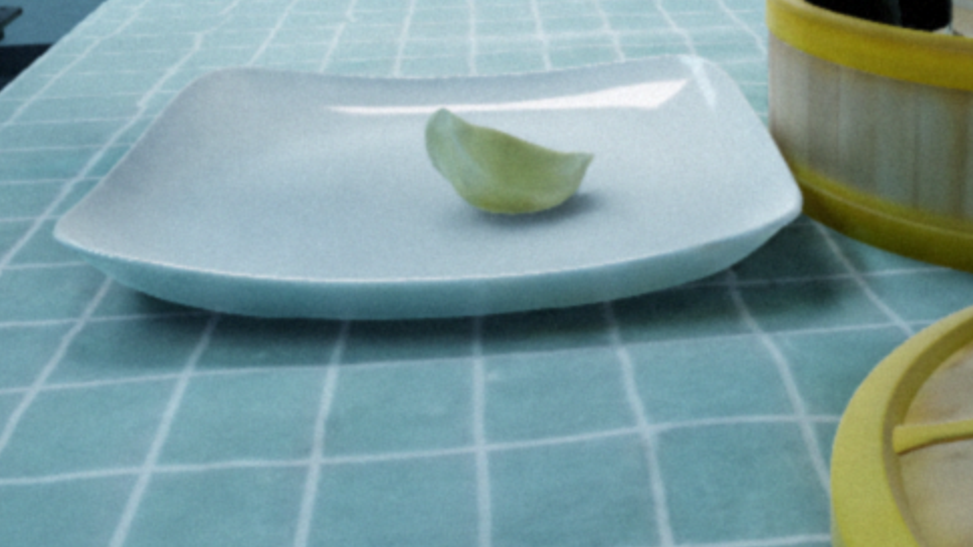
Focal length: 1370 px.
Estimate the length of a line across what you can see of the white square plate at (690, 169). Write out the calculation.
True size ~ 24.0 cm
Edges: (80, 199), (793, 179)
Size in pixels = sqrt((793 - 80)**2 + (199 - 179)**2) = 713 px
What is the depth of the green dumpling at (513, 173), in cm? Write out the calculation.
True size ~ 5.3 cm
Edges: (426, 147), (574, 192)
Size in pixels = sqrt((574 - 426)**2 + (192 - 147)**2) = 155 px
Distance from the camera = focal length * true size / size in pixels = 1370 * 5.3 / 155 = 46.8 cm
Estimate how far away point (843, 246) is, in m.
0.454
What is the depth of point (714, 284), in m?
0.426
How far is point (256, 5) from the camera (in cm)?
89.3
